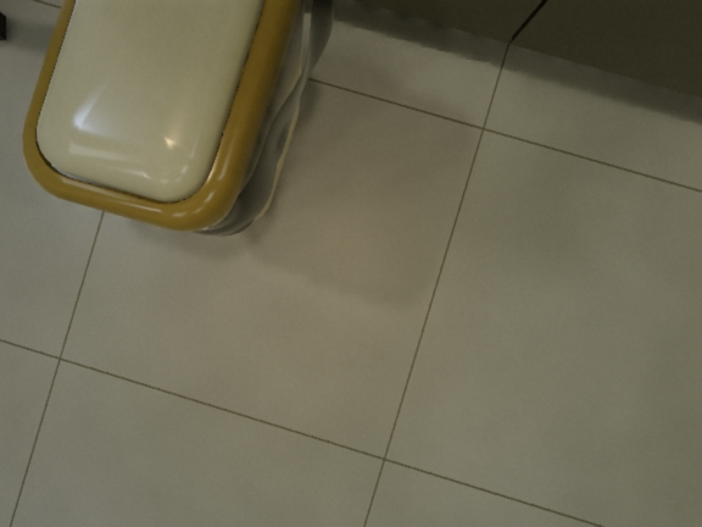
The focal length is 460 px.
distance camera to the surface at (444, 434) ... 32.2 in.
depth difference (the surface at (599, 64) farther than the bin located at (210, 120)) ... 14.5 in.
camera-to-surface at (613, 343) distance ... 33.1 in.
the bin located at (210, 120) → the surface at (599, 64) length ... 25.1 in.
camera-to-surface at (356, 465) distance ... 31.8 in.
